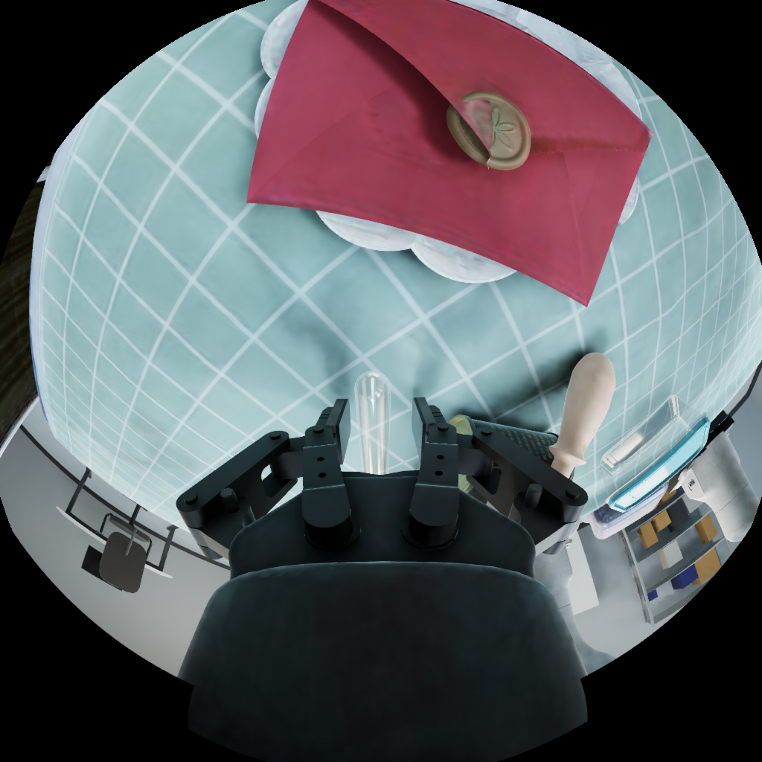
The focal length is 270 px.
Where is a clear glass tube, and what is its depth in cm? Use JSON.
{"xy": [370, 383], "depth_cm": 14.0}
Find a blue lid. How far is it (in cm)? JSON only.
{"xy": [638, 492], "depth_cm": 19.4}
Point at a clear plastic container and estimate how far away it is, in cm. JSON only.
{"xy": [614, 461], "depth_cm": 20.5}
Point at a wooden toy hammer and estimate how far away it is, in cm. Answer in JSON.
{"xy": [599, 373], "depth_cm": 12.6}
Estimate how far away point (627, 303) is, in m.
0.122
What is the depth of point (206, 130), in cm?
6.8
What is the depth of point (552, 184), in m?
0.076
